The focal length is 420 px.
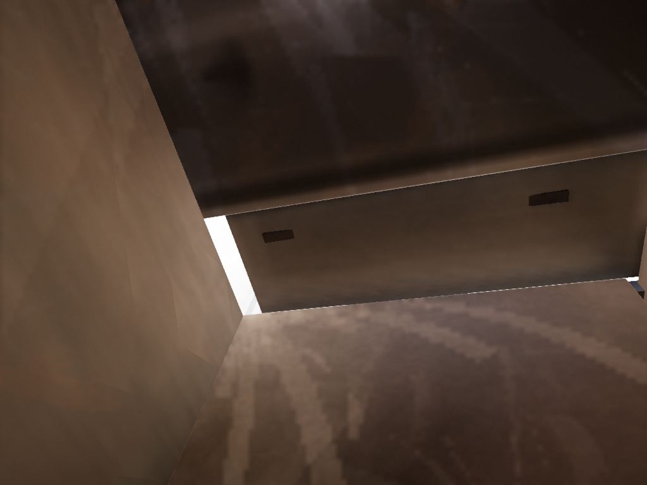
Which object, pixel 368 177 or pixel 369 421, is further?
pixel 368 177

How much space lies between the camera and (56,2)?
0.151 m

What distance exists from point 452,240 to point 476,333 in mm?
54

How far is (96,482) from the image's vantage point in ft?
0.463

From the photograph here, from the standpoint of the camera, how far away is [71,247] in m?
0.143

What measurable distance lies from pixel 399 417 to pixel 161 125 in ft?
0.573

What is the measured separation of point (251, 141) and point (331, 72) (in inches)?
2.05

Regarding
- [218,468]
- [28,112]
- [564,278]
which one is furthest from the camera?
[564,278]

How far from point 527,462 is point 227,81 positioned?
200 millimetres

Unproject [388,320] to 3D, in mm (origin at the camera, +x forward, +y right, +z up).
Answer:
(232, 36, -43)

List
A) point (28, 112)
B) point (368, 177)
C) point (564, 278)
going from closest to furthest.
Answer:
point (28, 112), point (368, 177), point (564, 278)

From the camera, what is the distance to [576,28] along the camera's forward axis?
169mm

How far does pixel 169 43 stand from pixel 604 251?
24.5cm

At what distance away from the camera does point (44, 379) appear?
12.7cm

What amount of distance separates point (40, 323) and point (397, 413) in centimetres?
13.7

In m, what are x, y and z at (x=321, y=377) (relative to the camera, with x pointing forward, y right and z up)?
(0.207, -0.001, -0.067)

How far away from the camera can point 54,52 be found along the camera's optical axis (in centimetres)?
14.7

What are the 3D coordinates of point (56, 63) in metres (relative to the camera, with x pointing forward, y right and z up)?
(0.147, -0.094, 0.063)

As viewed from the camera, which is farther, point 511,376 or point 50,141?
point 511,376

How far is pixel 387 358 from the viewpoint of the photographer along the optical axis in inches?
8.19

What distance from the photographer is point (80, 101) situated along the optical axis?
0.512 feet

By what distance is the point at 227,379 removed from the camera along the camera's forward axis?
0.221 meters

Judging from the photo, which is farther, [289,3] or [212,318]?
[212,318]
